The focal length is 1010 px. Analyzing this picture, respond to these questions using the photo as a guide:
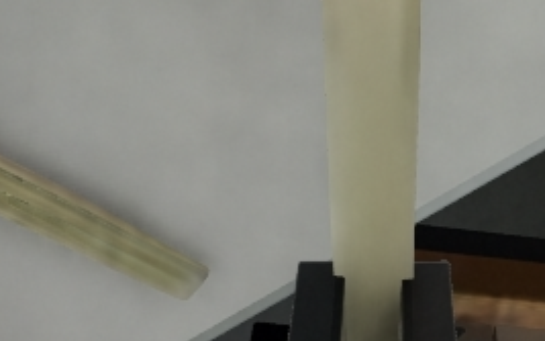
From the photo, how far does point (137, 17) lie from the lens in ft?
0.633

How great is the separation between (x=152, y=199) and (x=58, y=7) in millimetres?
47

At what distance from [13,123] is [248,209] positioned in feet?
0.166

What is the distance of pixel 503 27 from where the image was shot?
184 millimetres

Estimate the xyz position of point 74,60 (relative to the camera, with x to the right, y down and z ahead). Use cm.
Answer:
(-3.8, -2.1, 20.0)

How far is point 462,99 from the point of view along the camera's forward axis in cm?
19.4

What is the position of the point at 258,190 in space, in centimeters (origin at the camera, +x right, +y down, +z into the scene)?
(-0.3, 0.4, 21.4)

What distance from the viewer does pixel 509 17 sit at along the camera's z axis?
0.183 meters

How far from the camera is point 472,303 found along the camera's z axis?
1.197ft

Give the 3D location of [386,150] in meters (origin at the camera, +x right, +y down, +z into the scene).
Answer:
(0.014, -0.003, 0.124)

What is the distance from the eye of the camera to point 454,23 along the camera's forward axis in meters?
0.185

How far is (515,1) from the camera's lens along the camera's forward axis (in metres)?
0.180

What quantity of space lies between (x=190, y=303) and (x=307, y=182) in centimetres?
4.5

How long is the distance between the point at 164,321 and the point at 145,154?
48mm

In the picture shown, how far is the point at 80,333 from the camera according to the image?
0.807 feet

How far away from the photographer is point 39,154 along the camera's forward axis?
0.706 feet
